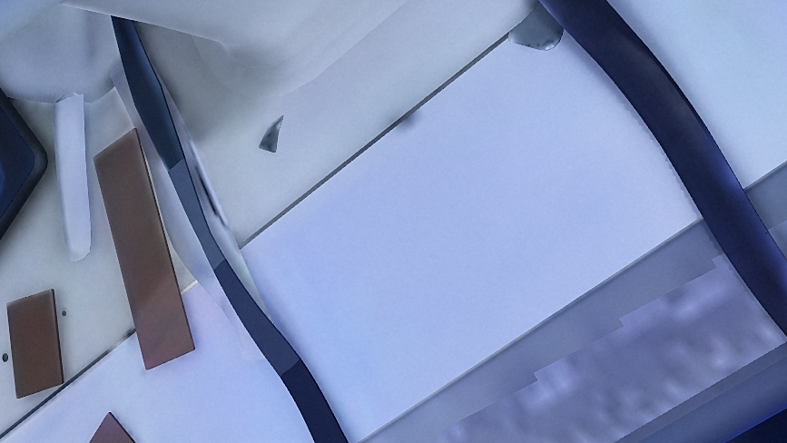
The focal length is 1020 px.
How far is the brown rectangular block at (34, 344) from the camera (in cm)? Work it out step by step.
True size ≈ 3.6 cm
Opposite edges: (29, 296), (40, 391)
Size in pixels = √((40 - 29)² + (391 - 296)²) = 96 px
Depth = focal length · true size / size in pixels = 1020 · 3.6 / 96 = 38.2 cm
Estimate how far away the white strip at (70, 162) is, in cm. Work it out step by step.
True size ≈ 6.3 cm
Opposite edges: (67, 98), (76, 261)
Size in pixels = √((76 - 67)² + (261 - 98)²) = 163 px
Depth = focal length · true size / size in pixels = 1020 · 6.3 / 163 = 39.4 cm
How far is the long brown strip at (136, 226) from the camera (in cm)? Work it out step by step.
True size ≈ 8.3 cm
Opposite edges: (115, 140), (170, 360)
Size in pixels = √((170 - 115)² + (360 - 140)²) = 227 px
Depth = focal length · true size / size in pixels = 1020 · 8.3 / 227 = 37.3 cm
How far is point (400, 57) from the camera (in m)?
0.322
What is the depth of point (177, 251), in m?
0.359
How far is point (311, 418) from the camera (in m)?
0.319
